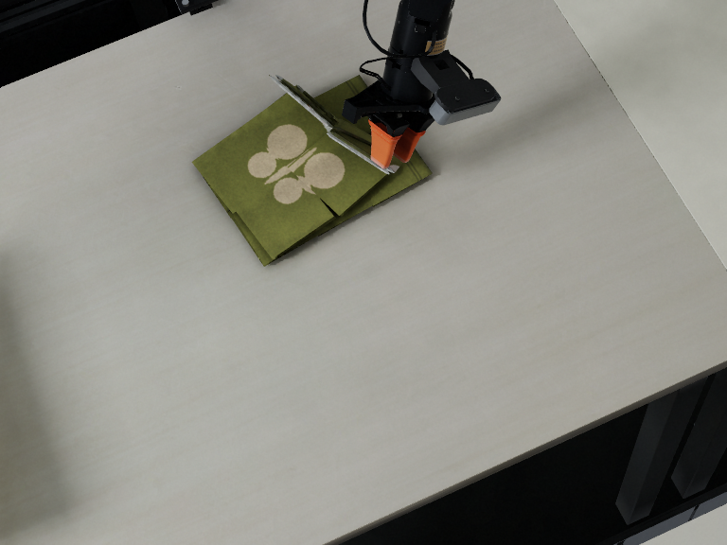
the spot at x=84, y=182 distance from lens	161 cm.
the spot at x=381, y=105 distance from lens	143 cm.
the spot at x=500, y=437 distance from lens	143 cm.
